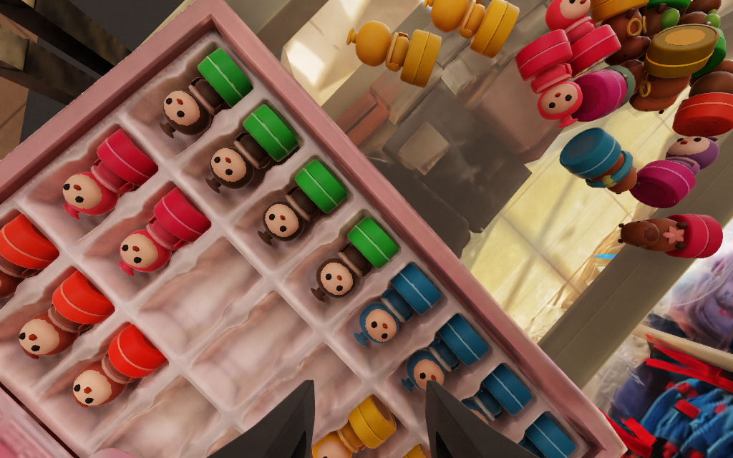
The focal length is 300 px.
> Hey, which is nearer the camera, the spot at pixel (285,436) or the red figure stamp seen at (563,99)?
The spot at pixel (285,436).
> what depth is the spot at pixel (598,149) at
13.9 cm.
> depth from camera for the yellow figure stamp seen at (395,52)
14.0 cm.
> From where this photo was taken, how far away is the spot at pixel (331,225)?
13.4 cm.
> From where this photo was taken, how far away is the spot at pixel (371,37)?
13.6 cm.
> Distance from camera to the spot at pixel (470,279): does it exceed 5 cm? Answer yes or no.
Yes.
